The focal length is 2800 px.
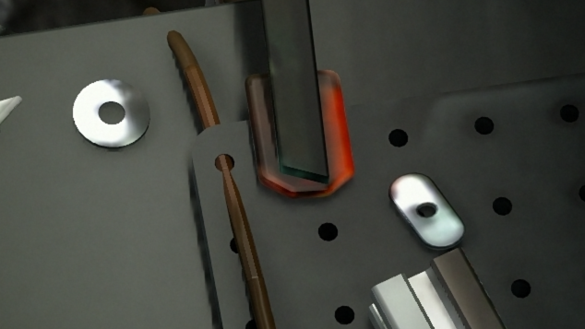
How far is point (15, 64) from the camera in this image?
81.5cm

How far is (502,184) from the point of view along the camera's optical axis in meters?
0.795

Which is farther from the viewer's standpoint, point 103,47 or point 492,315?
point 103,47

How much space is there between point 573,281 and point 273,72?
10.3 centimetres

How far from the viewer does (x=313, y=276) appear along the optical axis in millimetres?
781

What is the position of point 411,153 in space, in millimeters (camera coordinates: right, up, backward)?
(34, 3, -797)

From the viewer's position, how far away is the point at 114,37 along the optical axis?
0.820 m

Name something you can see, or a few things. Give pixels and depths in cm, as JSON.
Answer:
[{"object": "oblong metal plate", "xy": [437, 231], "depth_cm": 78.5}, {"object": "washer", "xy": [132, 95], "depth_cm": 81.1}]

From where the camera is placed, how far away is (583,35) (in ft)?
2.720

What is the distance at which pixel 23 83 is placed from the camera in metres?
0.813

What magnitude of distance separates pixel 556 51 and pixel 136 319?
5.90 inches

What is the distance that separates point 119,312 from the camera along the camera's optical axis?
2.583 feet

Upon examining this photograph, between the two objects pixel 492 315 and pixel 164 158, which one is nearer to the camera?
pixel 492 315

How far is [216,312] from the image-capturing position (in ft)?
2.589

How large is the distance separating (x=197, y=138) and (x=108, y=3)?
2.931ft

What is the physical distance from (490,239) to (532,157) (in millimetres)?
29

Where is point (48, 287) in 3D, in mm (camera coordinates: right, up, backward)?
(-69, -35, -789)
